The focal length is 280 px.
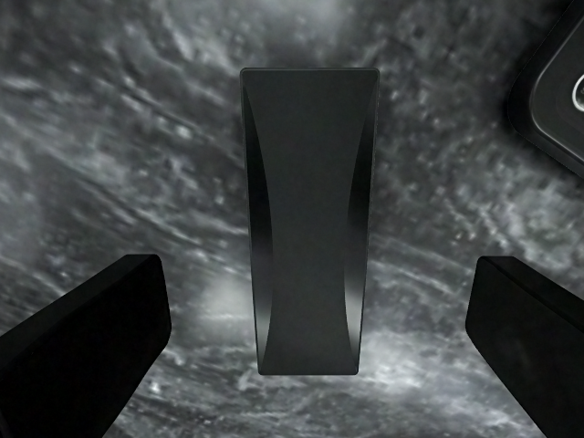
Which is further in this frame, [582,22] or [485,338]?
[582,22]

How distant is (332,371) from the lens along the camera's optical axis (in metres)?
0.117

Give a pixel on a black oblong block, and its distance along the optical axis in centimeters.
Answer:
(306,197), 9.5 centimeters

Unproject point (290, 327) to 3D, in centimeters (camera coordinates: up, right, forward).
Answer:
(-4.3, 0.0, 11.1)

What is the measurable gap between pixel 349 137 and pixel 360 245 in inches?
1.48

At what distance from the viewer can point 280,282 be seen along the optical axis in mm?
106

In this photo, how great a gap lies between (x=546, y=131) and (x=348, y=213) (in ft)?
0.261

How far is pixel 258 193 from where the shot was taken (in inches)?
3.74

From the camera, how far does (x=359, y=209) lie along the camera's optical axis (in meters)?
0.095

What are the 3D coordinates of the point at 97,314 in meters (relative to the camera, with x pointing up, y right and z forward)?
(-0.015, -0.032, 0.047)

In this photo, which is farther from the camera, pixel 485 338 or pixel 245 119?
pixel 245 119

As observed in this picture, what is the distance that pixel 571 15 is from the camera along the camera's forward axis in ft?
0.301

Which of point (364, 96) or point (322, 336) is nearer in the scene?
point (364, 96)

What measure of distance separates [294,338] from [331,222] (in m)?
0.051

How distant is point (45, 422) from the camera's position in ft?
0.122

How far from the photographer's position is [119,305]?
2.04 inches

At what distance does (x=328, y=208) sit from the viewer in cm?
9.6

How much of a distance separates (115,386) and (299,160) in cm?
7.3
